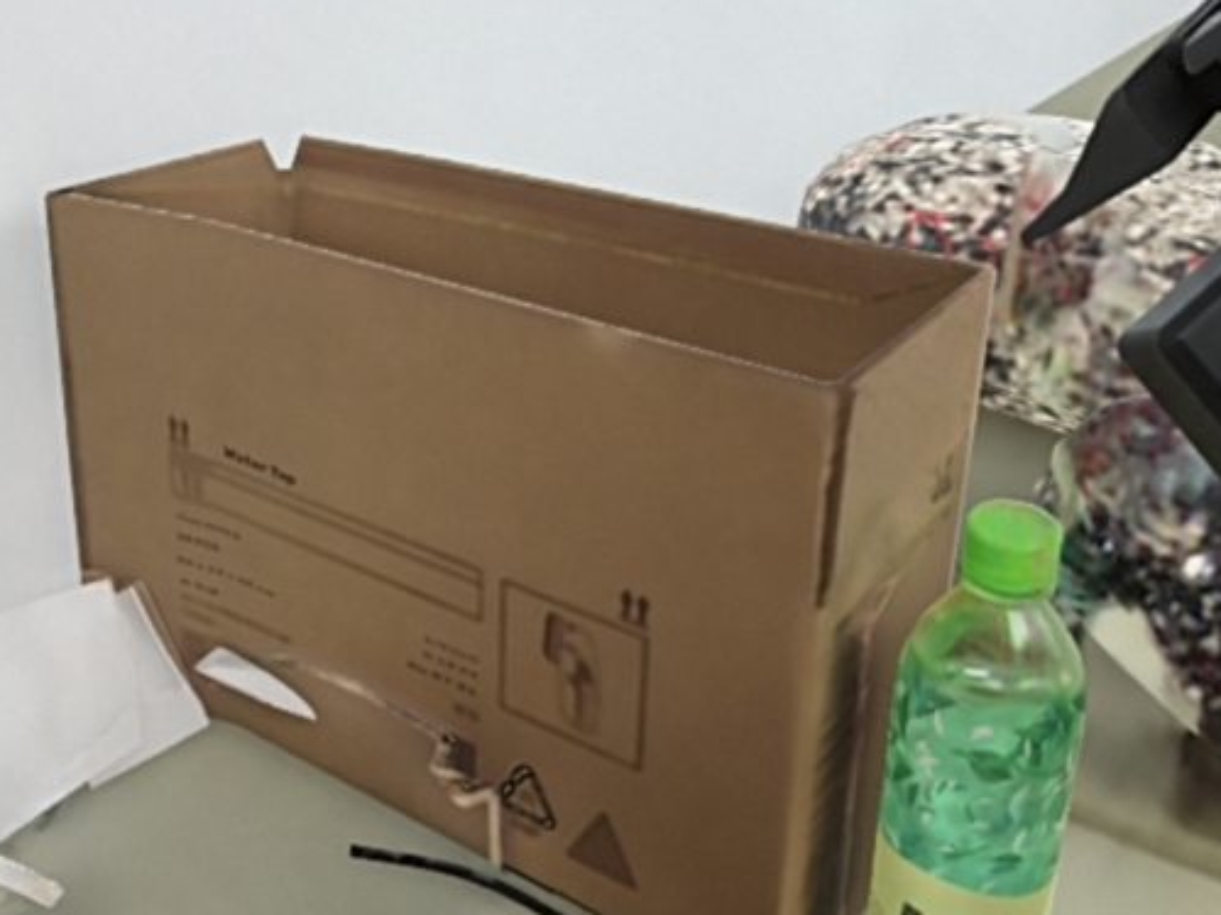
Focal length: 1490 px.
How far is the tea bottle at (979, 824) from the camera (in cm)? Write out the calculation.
True size ≈ 6.0 cm
Opposite edges: (881, 807), (1061, 839)
Size in pixels = √((1061 − 881)² + (839 − 807)²) = 183 px
Distance from the camera = focal length × true size / size in pixels = 1490 × 6.0 / 183 = 48.9 cm
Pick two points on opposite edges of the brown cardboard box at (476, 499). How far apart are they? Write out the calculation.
True size ≈ 27.8 cm
Opposite edges: (414, 821), (540, 176)
Size in pixels = √((540 − 414)² + (821 − 176)²) = 657 px
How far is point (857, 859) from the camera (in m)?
0.57
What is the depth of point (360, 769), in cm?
63.9
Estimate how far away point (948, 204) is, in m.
0.98
